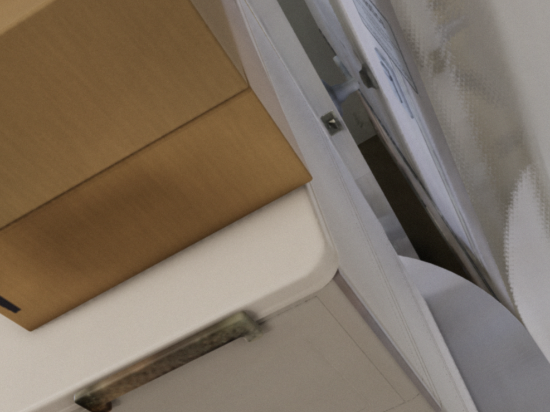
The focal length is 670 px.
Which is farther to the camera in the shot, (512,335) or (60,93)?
(512,335)

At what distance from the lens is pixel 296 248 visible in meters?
0.445

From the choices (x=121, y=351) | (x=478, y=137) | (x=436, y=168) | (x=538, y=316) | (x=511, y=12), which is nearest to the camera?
(x=511, y=12)

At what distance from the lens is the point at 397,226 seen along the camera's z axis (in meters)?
1.619

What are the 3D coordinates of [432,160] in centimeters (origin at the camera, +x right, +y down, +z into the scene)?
(27.3, -8.0, 116.0)

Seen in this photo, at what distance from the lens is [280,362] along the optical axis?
497 millimetres

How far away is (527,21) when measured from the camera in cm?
36.1

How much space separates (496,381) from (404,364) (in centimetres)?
70.5

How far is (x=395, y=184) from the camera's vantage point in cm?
247.9

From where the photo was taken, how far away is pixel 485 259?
122.1 cm

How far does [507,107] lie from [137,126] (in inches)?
10.73

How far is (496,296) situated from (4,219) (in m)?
1.176

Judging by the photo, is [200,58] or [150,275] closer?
[200,58]

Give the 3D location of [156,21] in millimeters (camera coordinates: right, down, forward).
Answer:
(-64, -100, 364)

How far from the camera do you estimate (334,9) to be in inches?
53.83

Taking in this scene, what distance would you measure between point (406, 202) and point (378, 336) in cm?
194.4

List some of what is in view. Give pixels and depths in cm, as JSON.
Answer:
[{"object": "brown cardboard box", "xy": [253, 140], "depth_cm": 43.7}]

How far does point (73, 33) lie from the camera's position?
14.11 inches
